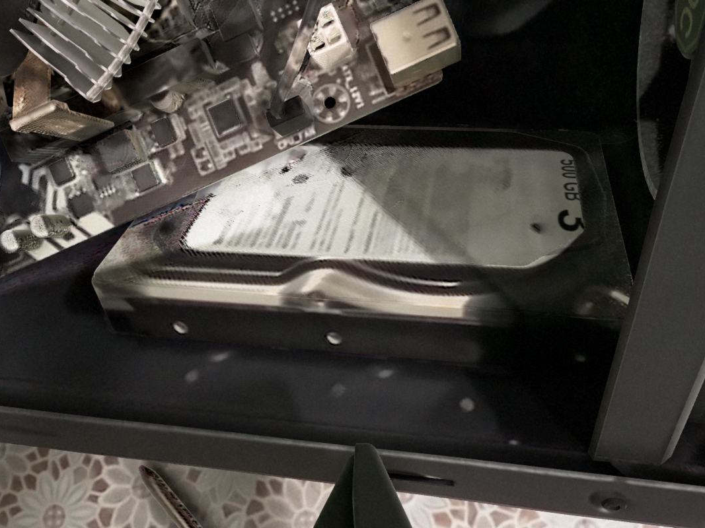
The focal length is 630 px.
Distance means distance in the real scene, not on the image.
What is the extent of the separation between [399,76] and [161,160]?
0.07m

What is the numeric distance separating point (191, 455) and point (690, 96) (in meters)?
0.13

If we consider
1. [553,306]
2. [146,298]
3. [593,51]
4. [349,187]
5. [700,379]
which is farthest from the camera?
[593,51]

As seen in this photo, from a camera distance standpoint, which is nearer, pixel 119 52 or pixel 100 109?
pixel 119 52

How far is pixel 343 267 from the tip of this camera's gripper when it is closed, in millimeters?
67

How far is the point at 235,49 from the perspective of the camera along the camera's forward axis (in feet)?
0.57

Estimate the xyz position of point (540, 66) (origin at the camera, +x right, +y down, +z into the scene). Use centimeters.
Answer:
(7.6, -8.0, 25.2)

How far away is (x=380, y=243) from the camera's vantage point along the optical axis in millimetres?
172

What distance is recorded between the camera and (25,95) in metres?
0.14

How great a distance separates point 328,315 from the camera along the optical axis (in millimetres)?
163

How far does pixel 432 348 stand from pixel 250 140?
0.254 ft

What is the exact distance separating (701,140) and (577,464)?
8.2cm

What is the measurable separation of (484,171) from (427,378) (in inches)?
2.78

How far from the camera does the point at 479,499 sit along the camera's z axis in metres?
0.14

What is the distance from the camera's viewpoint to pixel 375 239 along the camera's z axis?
0.570 feet

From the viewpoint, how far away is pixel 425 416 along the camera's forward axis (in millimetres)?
154

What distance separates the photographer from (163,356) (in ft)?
0.58

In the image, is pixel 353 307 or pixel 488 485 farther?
pixel 353 307

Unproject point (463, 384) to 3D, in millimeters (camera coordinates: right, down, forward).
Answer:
(28, 31, 161)

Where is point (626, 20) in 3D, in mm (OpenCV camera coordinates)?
(105, -94, 239)

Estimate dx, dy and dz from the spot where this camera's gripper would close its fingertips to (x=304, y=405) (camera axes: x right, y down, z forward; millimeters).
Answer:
(-14, -2, 48)

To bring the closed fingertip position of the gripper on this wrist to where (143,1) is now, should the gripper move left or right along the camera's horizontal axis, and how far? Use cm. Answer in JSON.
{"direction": "left", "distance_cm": 4.3}

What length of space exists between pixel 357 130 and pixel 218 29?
62 mm

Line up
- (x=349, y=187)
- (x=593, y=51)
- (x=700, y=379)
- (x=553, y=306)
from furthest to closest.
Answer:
1. (x=593, y=51)
2. (x=349, y=187)
3. (x=553, y=306)
4. (x=700, y=379)

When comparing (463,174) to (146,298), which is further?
(463,174)

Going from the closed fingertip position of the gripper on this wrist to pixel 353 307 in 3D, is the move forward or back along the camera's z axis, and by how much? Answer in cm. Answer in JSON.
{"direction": "forward", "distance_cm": 4.7}

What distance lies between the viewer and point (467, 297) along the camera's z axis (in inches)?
6.10
